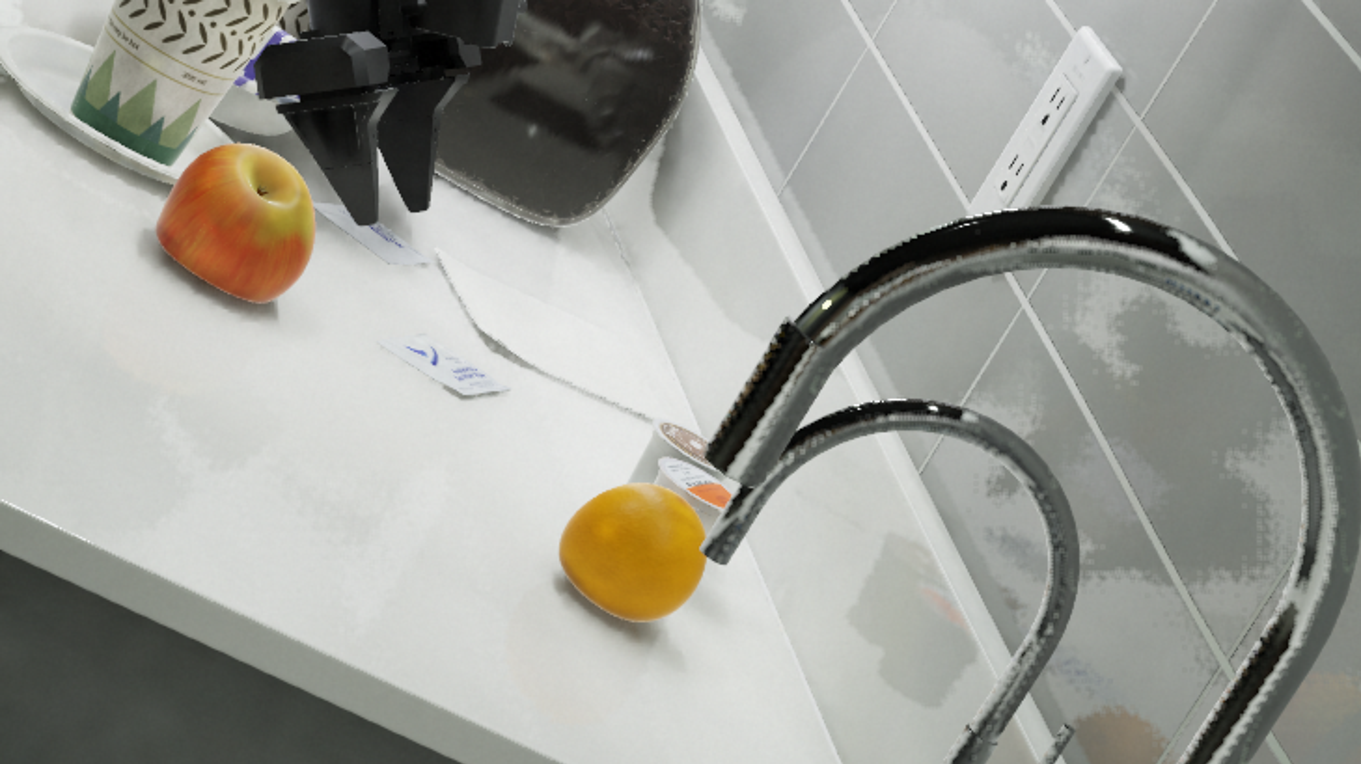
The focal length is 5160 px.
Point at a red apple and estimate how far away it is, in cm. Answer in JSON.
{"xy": [222, 228], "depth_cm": 248.4}
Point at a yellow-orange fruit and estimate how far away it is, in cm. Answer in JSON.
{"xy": [614, 548], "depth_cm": 238.4}
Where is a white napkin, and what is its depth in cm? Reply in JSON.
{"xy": [565, 336], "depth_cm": 278.4}
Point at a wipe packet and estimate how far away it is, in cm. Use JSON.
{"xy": [398, 254], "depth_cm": 274.4}
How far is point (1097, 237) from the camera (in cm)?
185.7
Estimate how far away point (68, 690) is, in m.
2.139
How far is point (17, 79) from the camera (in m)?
2.591
